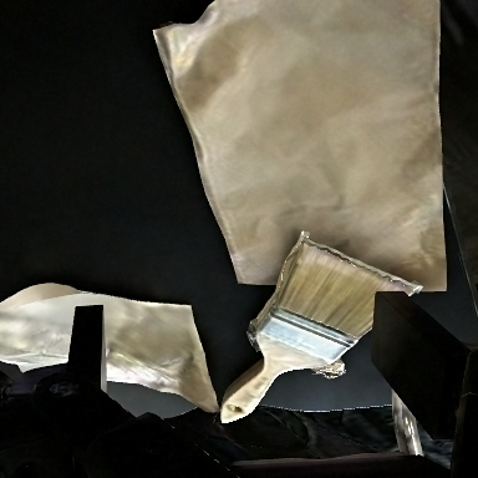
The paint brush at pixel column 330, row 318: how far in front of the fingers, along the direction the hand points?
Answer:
132mm
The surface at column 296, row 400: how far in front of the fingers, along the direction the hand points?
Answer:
202mm
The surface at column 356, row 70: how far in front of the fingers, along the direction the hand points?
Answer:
81mm
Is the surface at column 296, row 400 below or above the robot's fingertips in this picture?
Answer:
below
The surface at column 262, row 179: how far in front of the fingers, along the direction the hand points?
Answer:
125mm
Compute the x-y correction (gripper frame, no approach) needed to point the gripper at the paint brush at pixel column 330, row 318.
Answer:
right by 80mm, then down by 67mm
